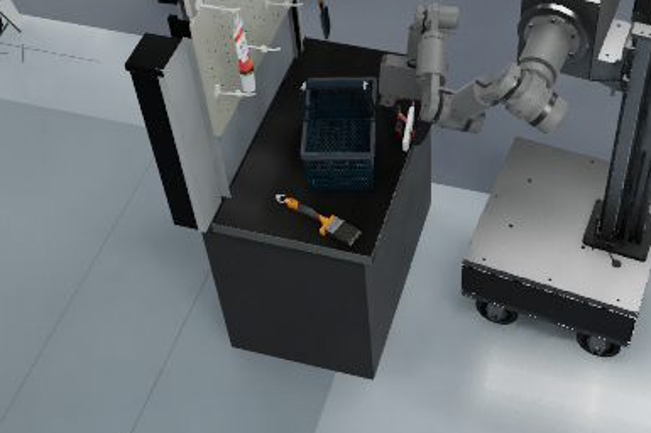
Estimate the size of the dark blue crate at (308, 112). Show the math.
Physical size ≈ 32.0 cm
Edges: (339, 78), (339, 189)
Apparent size = 189 − 78 = 111 px
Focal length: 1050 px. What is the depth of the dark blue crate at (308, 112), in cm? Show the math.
Distance from the camera = focal length × physical size / apparent size = 1050 × 32.0 / 111 = 302.7 cm
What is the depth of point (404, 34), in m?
4.333
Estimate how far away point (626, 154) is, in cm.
276.6
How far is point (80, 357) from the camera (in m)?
3.303
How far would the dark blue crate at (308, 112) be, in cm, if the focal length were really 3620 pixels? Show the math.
Distance from the camera = focal length × physical size / apparent size = 3620 × 32.0 / 111 = 1043.6 cm
